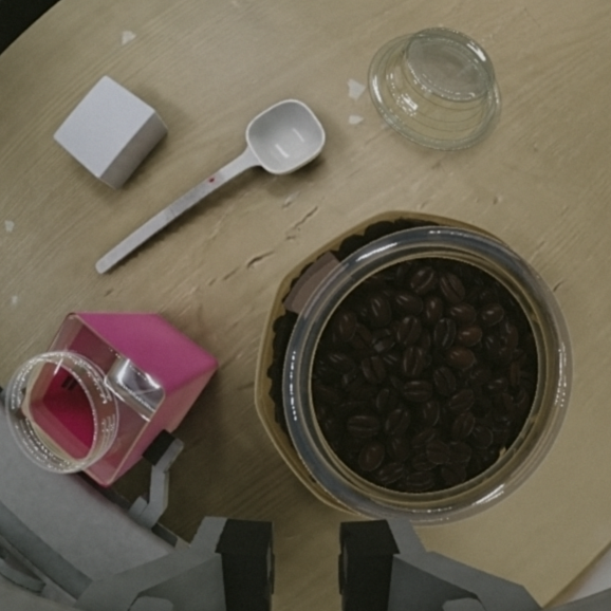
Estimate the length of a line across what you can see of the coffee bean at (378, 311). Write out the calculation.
Real size ≈ 1.0 cm
Opposite edges: (373, 293), (383, 325)
Size in pixels = √((383 − 373)² + (325 − 293)²) = 34 px
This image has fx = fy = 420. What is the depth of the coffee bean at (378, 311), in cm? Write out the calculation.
Depth = focal length × real size / size in pixels = 420 × 1.0 / 34 = 12.4 cm
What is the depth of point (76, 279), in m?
0.25
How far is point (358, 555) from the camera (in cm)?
6.3
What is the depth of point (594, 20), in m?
0.28
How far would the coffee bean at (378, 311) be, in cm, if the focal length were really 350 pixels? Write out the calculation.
Depth = focal length × real size / size in pixels = 350 × 1.0 / 34 = 10.3 cm
